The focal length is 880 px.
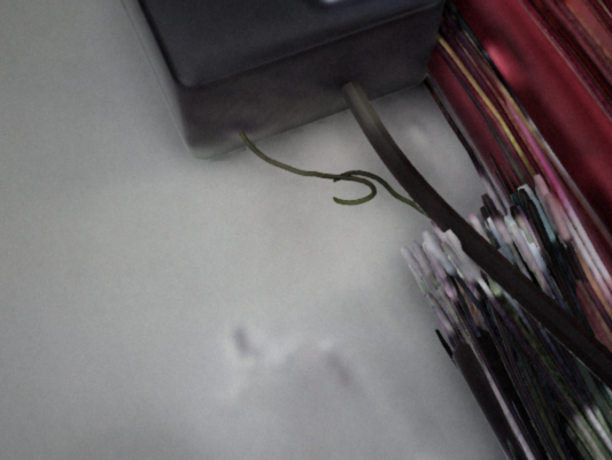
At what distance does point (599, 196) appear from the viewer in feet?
0.673

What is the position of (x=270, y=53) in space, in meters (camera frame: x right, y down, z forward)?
(-0.009, -0.043, 0.214)

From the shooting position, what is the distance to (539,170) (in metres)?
0.216

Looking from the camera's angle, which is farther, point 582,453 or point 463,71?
point 463,71

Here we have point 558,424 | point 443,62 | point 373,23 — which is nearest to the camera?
point 558,424

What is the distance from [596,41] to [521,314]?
83 mm

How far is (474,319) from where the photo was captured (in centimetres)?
21.8

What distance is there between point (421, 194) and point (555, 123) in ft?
0.124

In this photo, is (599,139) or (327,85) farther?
(327,85)

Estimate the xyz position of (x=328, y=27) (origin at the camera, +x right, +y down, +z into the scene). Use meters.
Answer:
(0.006, -0.050, 0.218)

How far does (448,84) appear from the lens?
0.783 ft

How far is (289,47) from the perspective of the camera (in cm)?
21.5

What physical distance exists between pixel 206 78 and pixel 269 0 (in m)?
0.028

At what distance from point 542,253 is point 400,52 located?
0.067 m

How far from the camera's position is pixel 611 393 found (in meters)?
0.198

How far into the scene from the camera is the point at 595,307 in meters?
0.203

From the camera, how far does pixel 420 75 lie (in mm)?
249
